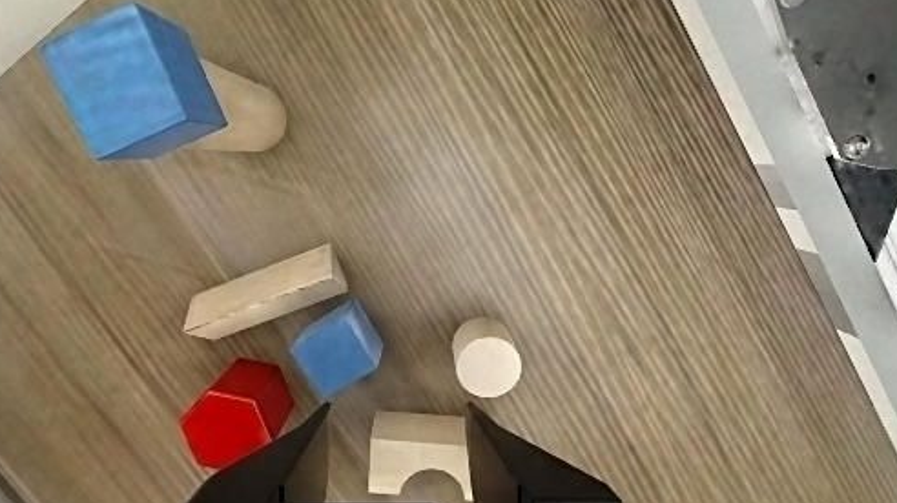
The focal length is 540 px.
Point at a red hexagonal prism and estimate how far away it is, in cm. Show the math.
Position in the image: (223, 423)
Opposite edges: (186, 437), (286, 382)
Apparent span = √((286 − 186)² + (437 − 382)²) = 114 px
Actual span ≈ 5.2 cm
Distance = focal length × actual span ÷ apparent span = 540 × 5.2 ÷ 114 = 24.6 cm
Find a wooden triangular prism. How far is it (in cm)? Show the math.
Position in the image: (299, 288)
Opposite edges: (185, 323), (340, 266)
Apparent span = √((340 − 185)² + (323 − 266)²) = 165 px
Actual span ≈ 7.7 cm
Distance = focal length × actual span ÷ apparent span = 540 × 7.7 ÷ 165 = 25.2 cm
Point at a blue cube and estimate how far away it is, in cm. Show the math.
Position in the image: (358, 350)
Opposite edges: (304, 370), (373, 328)
Apparent span = √((373 − 304)² + (370 − 328)²) = 81 px
Actual span ≈ 3.9 cm
Distance = focal length × actual span ÷ apparent span = 540 × 3.9 ÷ 81 = 26.0 cm
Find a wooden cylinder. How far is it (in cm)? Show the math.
Position in the image: (482, 354)
Opposite edges: (468, 321), (501, 394)
Apparent span = √((501 − 468)² + (394 − 321)²) = 80 px
Actual span ≈ 3.8 cm
Distance = focal length × actual span ÷ apparent span = 540 × 3.8 ÷ 80 = 25.6 cm
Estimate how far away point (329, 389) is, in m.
0.242
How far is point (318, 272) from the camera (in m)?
0.244
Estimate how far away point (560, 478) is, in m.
0.131
